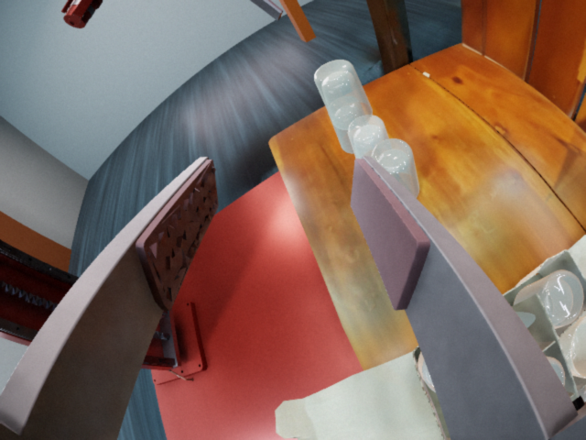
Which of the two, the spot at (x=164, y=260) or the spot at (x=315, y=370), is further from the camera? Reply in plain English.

Of the spot at (x=164, y=260) and the spot at (x=315, y=370), the camera is farther from the spot at (x=315, y=370).

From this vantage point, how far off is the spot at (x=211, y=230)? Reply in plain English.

The range from the camera to the spot at (x=211, y=230) is 64.8 cm.

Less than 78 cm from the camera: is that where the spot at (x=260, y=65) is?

no

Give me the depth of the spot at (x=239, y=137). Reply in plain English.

In camera coordinates, the spot at (x=239, y=137) has a depth of 127.2 cm.

